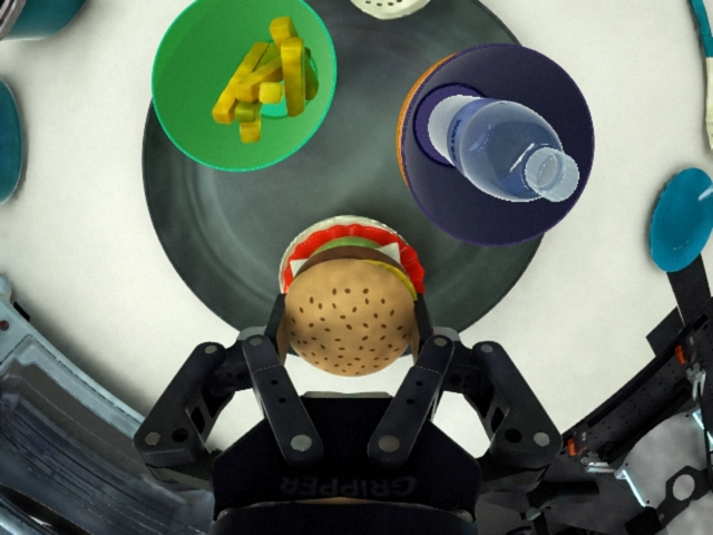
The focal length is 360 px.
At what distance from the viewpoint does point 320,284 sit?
0.158m

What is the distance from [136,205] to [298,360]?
180 millimetres

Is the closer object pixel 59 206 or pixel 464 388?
pixel 464 388

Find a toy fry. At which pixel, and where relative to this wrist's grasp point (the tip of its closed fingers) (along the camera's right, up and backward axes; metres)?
[280, 33], offset (-0.031, 0.125, 0.053)

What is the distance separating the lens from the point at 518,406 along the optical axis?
0.356 ft

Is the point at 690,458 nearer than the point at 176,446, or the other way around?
the point at 176,446

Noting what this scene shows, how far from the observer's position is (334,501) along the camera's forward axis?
6.2 cm

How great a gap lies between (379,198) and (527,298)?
0.481 feet

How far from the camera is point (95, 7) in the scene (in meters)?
0.162

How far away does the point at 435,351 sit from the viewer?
137 mm

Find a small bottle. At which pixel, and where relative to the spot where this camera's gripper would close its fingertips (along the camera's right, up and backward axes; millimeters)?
[504,156], offset (49, 53, 90)

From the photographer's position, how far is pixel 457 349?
0.146 metres

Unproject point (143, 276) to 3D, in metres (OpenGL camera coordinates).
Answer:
(-0.173, -0.008, -0.260)

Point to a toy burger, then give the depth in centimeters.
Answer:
[354,270], 15.8 centimeters

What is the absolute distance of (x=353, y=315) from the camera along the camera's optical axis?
156mm

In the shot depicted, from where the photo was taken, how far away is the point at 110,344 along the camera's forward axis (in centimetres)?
29.5

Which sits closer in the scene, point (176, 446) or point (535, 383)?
point (176, 446)

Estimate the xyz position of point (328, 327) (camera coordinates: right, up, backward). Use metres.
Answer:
(-0.013, -0.026, -0.159)

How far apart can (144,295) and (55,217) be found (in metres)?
0.109

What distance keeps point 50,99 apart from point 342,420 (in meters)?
0.304
